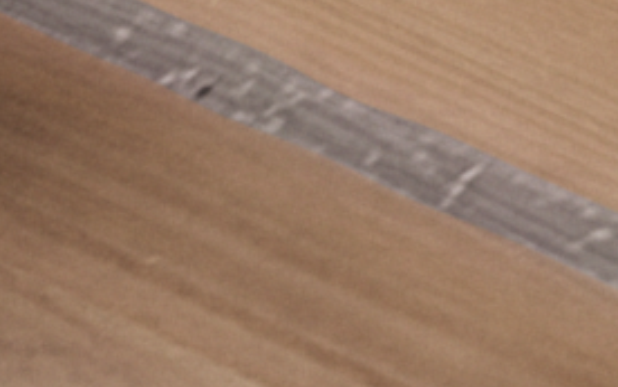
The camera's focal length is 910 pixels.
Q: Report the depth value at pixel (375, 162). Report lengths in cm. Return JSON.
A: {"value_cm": 26.9}
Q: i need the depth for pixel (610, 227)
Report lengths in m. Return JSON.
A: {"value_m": 0.249}
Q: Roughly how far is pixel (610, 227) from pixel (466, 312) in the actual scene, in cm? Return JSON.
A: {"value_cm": 4.8}
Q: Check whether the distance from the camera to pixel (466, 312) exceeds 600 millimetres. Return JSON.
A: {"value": false}
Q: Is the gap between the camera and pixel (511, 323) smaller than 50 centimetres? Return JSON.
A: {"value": true}
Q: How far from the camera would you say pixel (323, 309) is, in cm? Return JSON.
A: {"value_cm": 25.4}
